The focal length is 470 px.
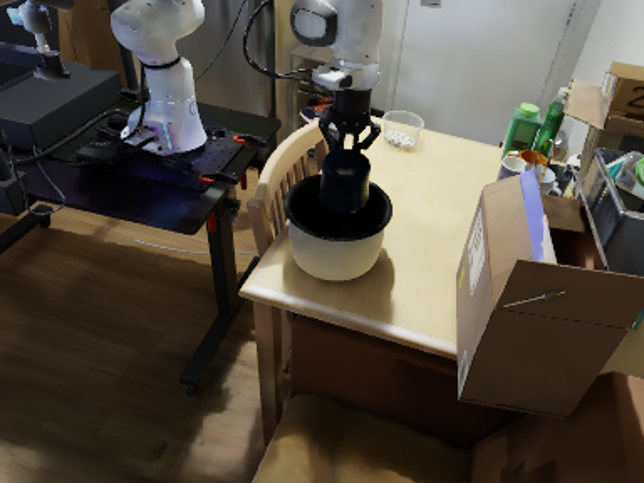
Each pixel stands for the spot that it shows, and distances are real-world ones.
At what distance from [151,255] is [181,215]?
1.077m

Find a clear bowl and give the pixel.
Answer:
(396, 124)

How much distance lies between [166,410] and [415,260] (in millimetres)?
1048

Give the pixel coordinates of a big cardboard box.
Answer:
[507,326]

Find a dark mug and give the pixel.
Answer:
(341, 176)

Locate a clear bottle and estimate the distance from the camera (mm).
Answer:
[628,166], 770 mm

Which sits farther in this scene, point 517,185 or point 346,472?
point 346,472

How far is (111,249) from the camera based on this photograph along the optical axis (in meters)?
2.220

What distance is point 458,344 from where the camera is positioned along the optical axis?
3.027ft

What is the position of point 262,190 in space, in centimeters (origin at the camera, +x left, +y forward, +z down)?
(13.6, 114.2, -12.5)

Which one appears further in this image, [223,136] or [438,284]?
[223,136]

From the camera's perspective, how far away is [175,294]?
2042mm

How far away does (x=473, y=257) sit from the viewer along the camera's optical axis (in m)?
0.896

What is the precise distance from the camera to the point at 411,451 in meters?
1.103

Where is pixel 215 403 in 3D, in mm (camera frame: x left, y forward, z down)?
(349, 1698, 546)

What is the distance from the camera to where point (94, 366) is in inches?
70.66

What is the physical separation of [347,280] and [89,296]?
1364 mm

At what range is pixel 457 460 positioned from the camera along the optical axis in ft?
3.614

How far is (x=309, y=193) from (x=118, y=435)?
1.059 m

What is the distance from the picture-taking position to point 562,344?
705mm

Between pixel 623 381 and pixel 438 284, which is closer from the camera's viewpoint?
pixel 623 381
